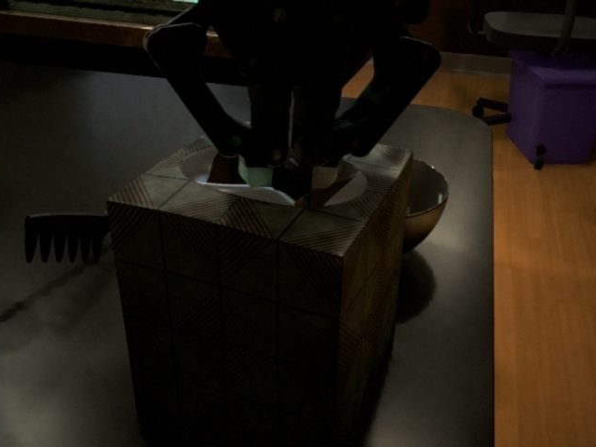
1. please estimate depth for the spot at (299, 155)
Approx. 29.7 centimetres
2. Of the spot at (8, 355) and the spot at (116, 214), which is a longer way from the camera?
The spot at (8, 355)
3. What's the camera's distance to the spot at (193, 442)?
Approx. 33.2 centimetres
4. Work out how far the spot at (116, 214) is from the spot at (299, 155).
Approx. 8.4 centimetres
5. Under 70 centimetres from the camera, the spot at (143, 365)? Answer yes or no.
Yes
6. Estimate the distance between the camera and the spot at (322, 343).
Approx. 26.8 centimetres
